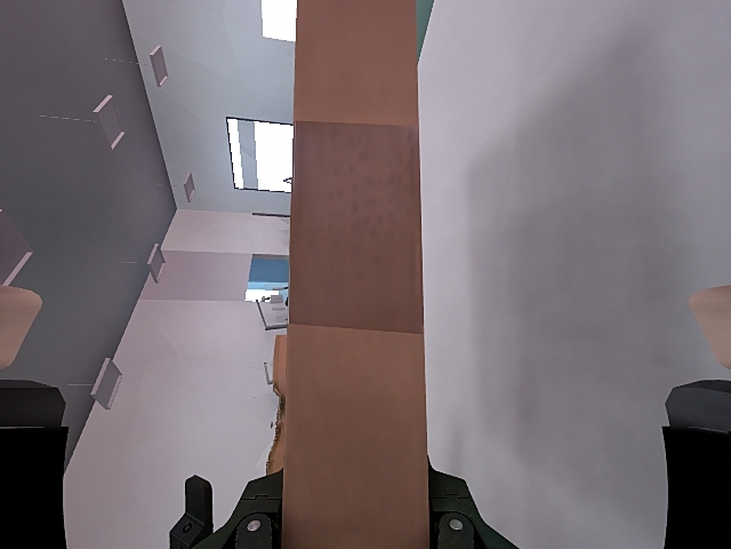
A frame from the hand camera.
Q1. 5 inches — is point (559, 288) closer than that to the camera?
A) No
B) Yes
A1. A

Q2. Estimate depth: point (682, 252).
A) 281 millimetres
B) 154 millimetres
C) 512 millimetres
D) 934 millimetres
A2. B

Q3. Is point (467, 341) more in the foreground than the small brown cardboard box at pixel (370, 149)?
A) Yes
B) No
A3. B

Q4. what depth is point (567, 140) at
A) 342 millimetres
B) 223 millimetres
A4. B

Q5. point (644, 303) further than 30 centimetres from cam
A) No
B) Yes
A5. A

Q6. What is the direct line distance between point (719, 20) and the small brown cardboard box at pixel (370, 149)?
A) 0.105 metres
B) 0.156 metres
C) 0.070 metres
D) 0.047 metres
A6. B

